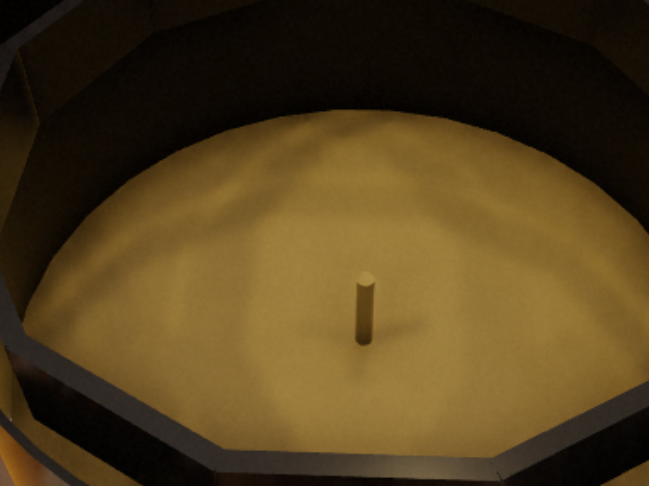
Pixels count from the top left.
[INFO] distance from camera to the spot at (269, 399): 9 cm
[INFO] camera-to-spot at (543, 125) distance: 11 cm
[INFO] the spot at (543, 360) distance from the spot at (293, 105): 4 cm
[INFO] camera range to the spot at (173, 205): 10 cm
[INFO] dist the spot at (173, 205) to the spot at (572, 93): 4 cm
